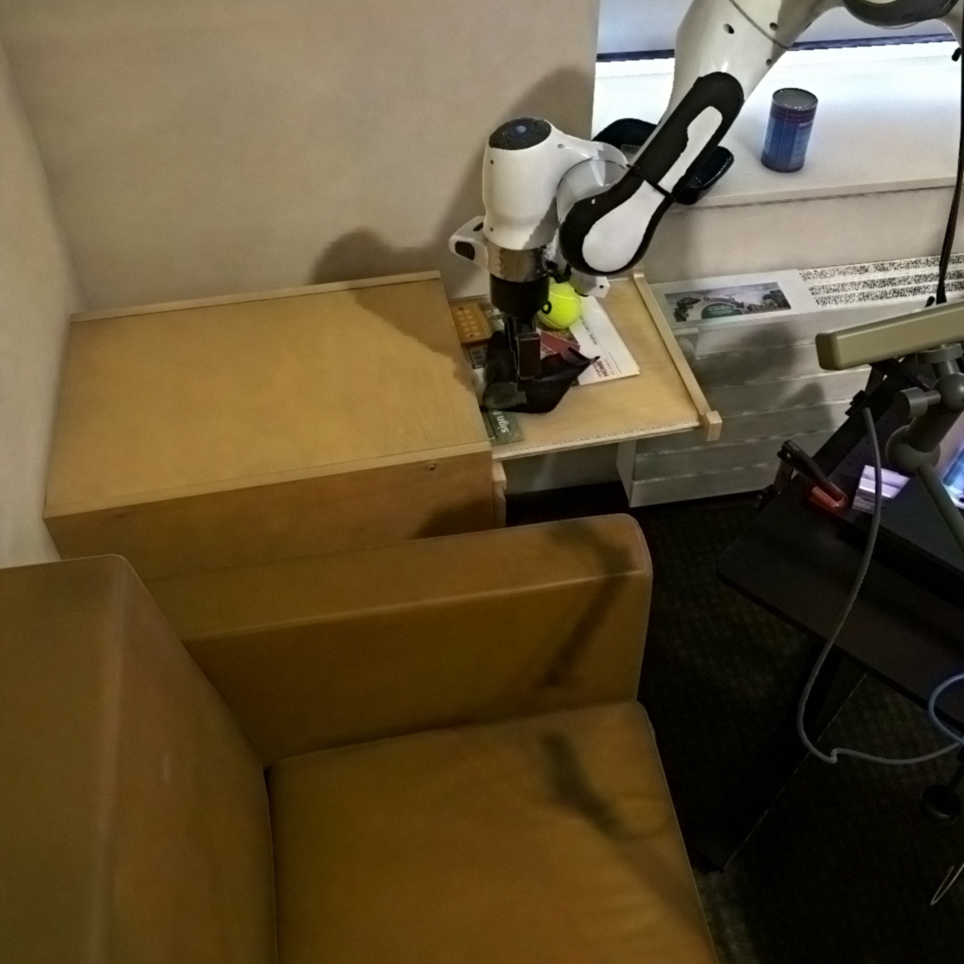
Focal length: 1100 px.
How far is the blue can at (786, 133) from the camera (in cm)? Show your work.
True size ≈ 13.5 cm
Opposite edges: (778, 172), (797, 88)
Apparent size = √((797 − 778)² + (172 − 88)²) = 86 px
Distance from the camera = focal length × true size / apparent size = 1100 × 13.5 / 86 = 172.7 cm
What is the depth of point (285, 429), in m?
1.446
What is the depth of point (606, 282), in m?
1.343
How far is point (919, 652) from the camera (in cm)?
123.4
